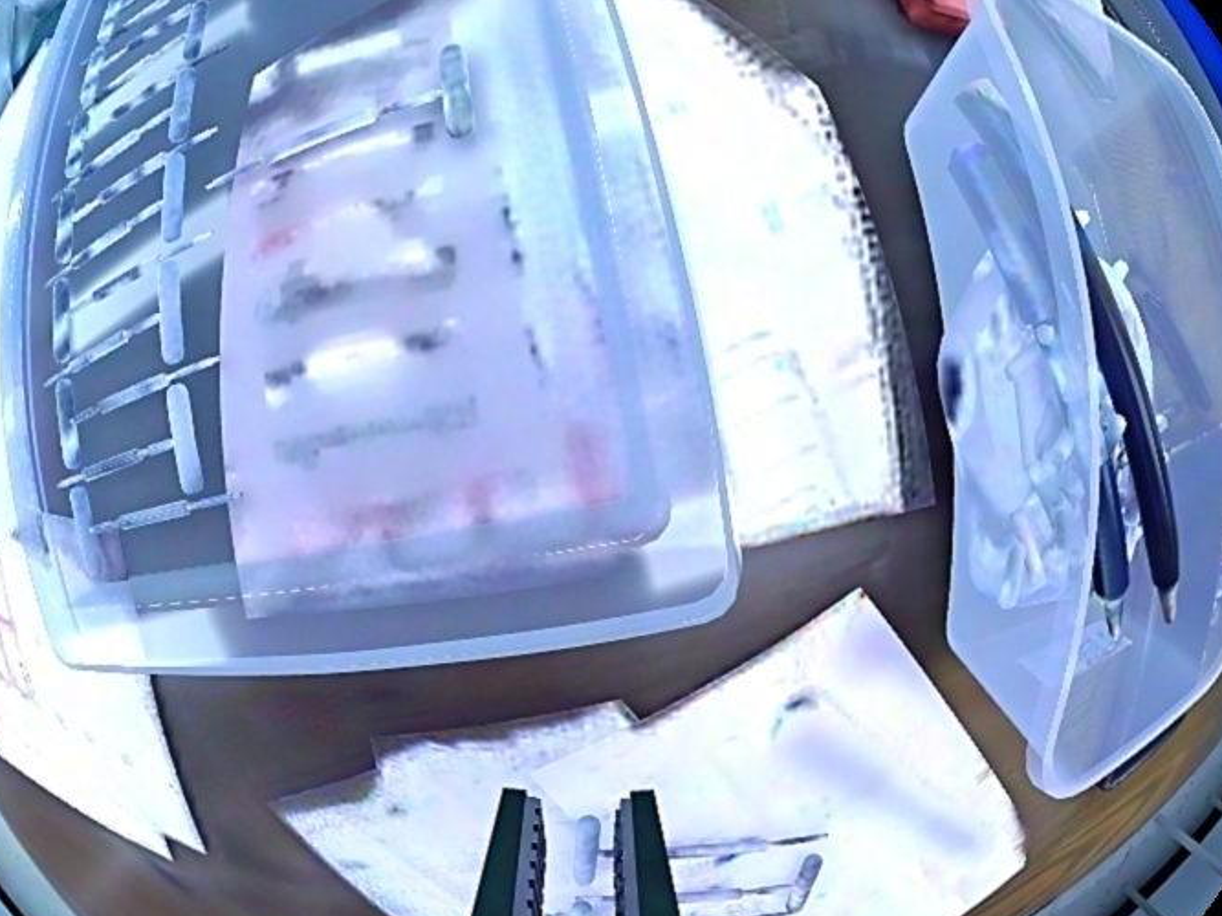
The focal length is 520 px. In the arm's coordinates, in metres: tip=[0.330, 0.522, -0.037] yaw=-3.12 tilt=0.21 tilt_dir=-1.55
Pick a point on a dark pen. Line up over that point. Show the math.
Dark pen: pixel (1142, 469)
Spot straight below the gripper: (581, 744)
Error right in the picture ≈ 0.146 m
Error up in the picture ≈ 0.077 m
Picture right, in the arm's axes = (cos(yaw), sin(yaw)) = (cos(-3.12), sin(-3.12)) = (-1.000, -0.022)
Picture up, in the arm's axes = (-sin(yaw), cos(yaw)) = (0.022, -1.000)
Move = error right × picture right + error up × picture up = 0.146 × (-1.000, -0.022) + 0.077 × (0.022, -1.000) = (-0.144, -0.080) m
Goal = tip + move = (0.330, 0.522) + (-0.144, -0.080) = (0.186, 0.442) m
Length of the move = √((-0.144)² + (-0.080)²) = 0.165 m
Lined up before moving (within 0.02 m)? 0.165 ≥ 0.02, so no
